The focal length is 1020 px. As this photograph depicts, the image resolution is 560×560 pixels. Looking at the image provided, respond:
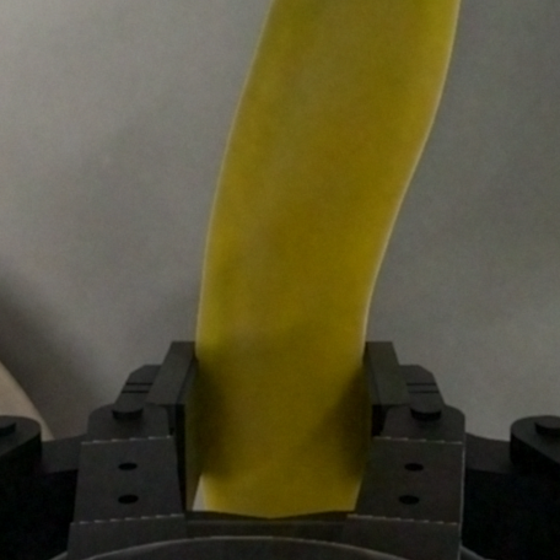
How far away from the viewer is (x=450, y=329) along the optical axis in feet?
0.85

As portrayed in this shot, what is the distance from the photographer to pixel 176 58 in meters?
0.24

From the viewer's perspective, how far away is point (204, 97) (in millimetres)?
244

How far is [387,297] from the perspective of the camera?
25.6 centimetres

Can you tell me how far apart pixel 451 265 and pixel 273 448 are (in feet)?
0.30

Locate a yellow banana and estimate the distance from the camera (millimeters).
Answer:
[270, 290], 174 millimeters

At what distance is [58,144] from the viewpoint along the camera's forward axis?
247 millimetres

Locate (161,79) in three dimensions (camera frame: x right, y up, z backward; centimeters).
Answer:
(-2.9, 4.9, -24.3)

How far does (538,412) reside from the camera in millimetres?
263

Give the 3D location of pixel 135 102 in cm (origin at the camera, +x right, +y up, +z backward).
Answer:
(-3.5, 4.3, -24.4)

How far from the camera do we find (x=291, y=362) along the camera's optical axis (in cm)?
17.9

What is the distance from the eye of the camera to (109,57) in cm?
24.2

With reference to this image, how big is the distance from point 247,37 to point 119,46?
3.1 cm
